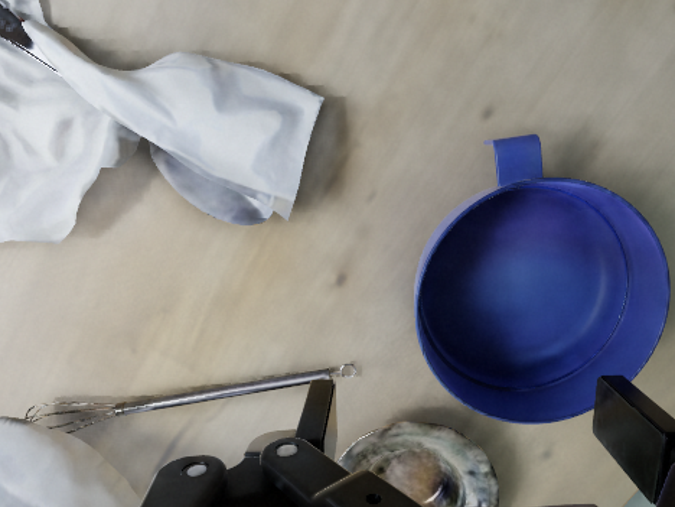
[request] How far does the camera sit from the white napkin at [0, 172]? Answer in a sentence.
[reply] That's 24.5 cm.
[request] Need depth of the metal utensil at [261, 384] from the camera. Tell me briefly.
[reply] 25.1 cm or so.
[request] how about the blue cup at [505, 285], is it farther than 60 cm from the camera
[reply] no
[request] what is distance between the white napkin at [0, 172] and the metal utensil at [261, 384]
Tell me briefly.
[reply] Around 15.5 cm, point to point.
